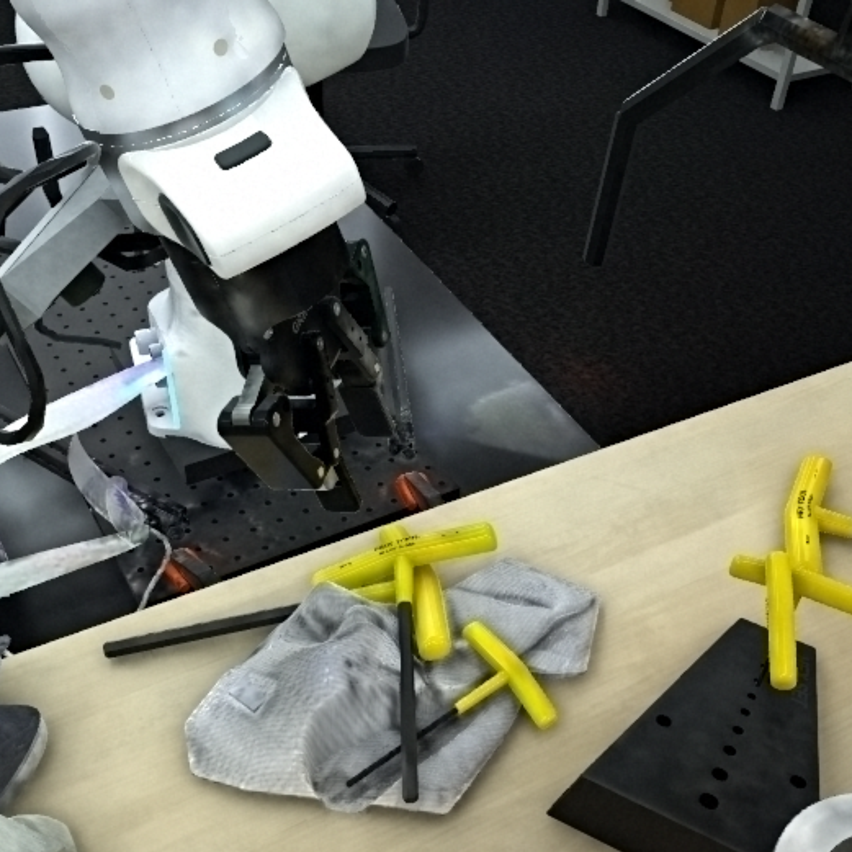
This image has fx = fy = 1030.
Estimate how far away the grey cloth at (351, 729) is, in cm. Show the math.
Actual size ≈ 15.0 cm
Endpoints: (250, 655), (454, 805)
Apparent size = sqrt((454 - 250)^2 + (805 - 655)^2) = 253 px
Distance from the camera = focal length * actual size / apparent size = 1030 * 15.0 / 253 = 61.1 cm
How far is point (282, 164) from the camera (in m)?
0.371
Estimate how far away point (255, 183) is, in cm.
36.8
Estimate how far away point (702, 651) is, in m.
0.681
